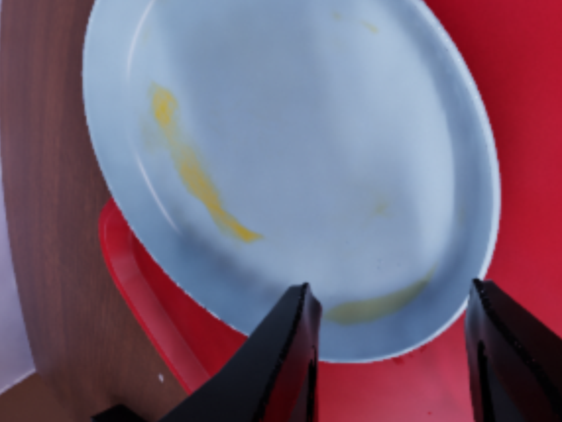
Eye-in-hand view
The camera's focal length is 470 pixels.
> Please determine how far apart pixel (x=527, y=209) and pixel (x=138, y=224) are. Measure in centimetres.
About 18.1 cm, straight-line.
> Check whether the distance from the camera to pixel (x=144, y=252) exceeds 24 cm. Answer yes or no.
Yes.
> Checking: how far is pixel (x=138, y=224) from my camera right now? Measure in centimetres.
Pixel (x=138, y=224) sits about 23.6 cm away.
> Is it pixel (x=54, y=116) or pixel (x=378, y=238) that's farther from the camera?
pixel (x=54, y=116)
